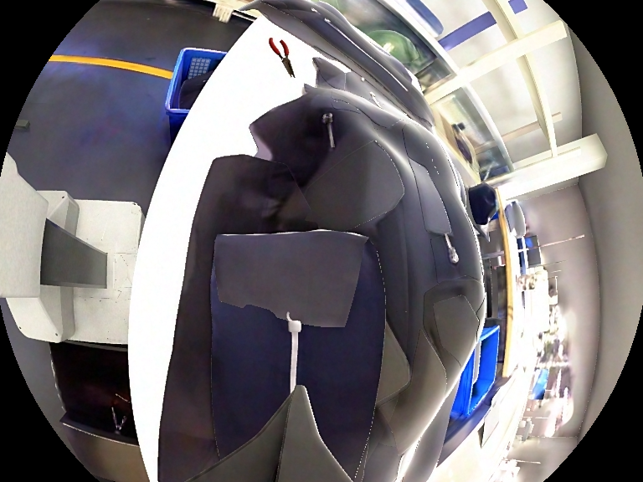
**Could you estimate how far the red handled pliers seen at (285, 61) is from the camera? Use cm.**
The camera is 29.2 centimeters from the red handled pliers seen at (285, 61).

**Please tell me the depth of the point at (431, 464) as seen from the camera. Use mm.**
Its depth is about 298 millimeters.

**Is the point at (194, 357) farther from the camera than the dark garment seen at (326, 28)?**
no

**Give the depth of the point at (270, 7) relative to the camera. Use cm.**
Roughly 29.3 centimeters from the viewpoint.

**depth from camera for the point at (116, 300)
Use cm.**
About 51.7 centimeters from the camera.

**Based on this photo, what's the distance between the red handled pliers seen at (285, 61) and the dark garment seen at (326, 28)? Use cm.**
Roughly 23.5 centimeters in a straight line.

